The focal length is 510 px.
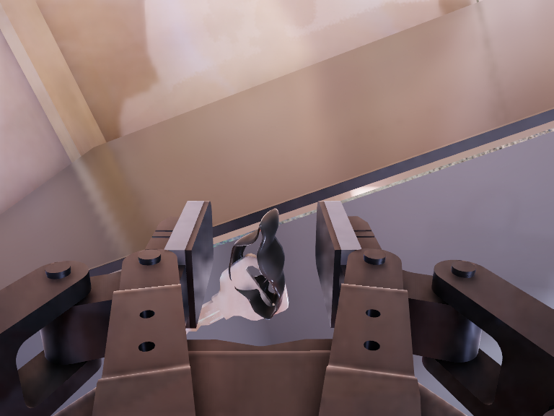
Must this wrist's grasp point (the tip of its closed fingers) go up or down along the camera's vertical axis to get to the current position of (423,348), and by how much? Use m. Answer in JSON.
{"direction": "down", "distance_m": 0.022}

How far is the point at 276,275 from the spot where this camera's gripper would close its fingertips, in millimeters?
20

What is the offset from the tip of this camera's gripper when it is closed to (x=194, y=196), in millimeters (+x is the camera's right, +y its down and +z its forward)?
(-44, -16, 140)

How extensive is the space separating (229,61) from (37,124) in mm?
279

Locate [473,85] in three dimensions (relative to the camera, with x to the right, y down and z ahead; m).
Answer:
(0.115, -0.072, 0.298)

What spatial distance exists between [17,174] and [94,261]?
14.67 inches

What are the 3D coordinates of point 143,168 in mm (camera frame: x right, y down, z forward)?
(-115, -34, 436)

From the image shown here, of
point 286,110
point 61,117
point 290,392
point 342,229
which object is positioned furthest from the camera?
point 61,117

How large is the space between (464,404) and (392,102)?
9.93 inches

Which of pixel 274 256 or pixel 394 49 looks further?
pixel 394 49

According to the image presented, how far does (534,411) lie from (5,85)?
0.65 metres

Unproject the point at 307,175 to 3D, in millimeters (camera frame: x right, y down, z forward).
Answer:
(15, -16, 255)

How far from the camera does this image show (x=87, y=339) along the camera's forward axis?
10.9cm

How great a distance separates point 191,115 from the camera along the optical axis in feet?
2.19

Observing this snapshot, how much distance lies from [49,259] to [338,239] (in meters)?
0.21

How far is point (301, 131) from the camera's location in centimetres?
35.1

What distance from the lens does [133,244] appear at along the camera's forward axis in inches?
9.98

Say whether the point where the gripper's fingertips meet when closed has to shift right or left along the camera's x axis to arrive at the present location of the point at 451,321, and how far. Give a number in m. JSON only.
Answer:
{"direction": "right", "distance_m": 0.041}

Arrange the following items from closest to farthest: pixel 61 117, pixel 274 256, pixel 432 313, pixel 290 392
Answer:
pixel 290 392, pixel 432 313, pixel 274 256, pixel 61 117

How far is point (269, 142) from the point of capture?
0.35 m

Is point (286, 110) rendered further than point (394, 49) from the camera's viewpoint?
No

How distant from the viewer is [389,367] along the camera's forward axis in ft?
0.24

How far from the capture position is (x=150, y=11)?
72.5 cm

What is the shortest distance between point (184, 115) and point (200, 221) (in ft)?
1.89

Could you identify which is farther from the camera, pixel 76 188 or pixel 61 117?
pixel 61 117

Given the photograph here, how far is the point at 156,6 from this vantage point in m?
0.72

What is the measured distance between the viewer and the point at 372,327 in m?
0.08
